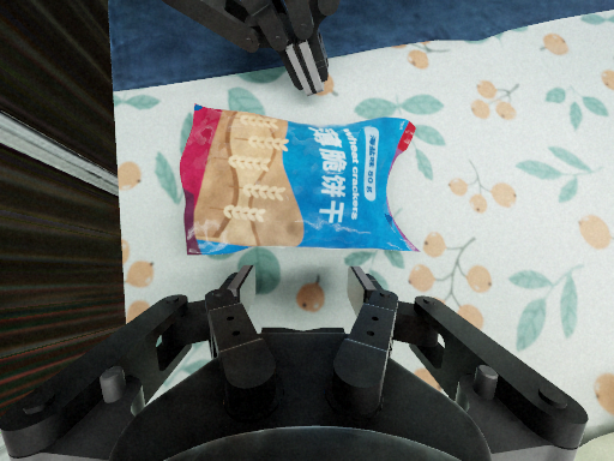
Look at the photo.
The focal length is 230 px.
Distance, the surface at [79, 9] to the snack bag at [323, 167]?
19.6 inches
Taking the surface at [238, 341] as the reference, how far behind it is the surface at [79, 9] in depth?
10.9 inches behind.
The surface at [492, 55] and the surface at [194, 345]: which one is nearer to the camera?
The surface at [194, 345] sits closer.
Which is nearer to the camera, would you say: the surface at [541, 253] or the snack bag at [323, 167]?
The closer one is the snack bag at [323, 167].
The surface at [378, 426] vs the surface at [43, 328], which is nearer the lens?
the surface at [378, 426]
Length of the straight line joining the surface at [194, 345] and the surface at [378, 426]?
5.9 inches or so.
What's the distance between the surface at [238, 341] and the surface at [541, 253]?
They're about 9.6 inches apart.
